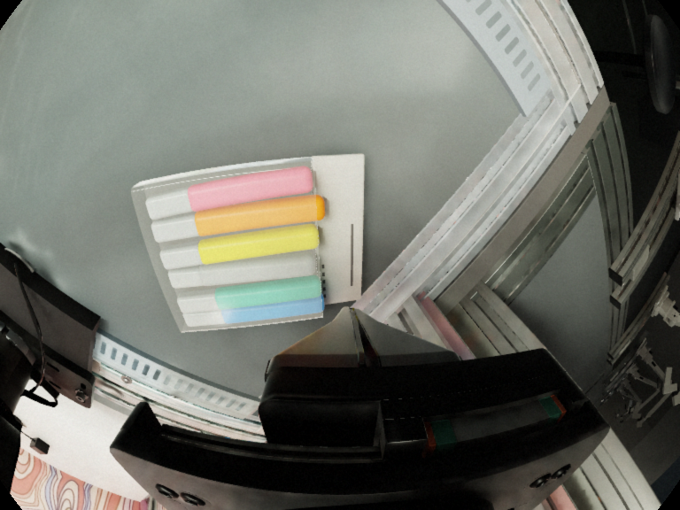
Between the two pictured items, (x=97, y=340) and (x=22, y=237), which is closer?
(x=22, y=237)

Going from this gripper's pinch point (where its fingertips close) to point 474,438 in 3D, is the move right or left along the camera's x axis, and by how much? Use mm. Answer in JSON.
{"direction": "right", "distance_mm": 16}

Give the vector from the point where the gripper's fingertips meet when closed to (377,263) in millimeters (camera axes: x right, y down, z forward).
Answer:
(19, -26, 58)

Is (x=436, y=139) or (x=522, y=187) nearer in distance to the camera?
(x=436, y=139)

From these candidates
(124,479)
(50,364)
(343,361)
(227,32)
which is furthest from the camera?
(124,479)

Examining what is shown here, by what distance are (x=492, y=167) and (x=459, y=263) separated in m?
0.08

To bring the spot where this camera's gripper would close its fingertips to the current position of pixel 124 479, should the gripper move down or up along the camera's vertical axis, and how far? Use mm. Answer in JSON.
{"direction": "down", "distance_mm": 460}

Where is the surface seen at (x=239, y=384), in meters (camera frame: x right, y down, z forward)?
(-0.092, 0.119, 0.228)

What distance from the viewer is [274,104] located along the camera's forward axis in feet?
0.43

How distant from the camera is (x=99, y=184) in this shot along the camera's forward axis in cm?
12.3

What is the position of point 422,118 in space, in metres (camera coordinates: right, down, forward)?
(0.049, -0.082, 0.149)

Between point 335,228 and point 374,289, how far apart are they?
0.197 feet

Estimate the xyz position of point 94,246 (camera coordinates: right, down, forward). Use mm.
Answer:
(-166, -6, 139)

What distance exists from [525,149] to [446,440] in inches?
8.40

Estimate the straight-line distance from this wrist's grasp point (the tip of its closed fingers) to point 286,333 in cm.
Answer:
9.1

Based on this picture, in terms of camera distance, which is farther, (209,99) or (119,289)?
(119,289)

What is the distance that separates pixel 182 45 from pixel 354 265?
0.17m

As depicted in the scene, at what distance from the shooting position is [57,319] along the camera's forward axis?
0.448 feet

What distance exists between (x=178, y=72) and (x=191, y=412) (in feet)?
0.98

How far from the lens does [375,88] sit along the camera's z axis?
0.14 m

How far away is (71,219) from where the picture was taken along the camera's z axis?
0.12m

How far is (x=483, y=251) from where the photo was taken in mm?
209

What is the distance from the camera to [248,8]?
0.10 metres

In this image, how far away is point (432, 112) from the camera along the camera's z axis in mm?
148

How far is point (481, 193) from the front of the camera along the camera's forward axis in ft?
0.60

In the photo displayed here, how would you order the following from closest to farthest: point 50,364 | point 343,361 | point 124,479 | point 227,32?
point 343,361
point 227,32
point 50,364
point 124,479

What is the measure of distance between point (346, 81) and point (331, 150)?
0.132ft
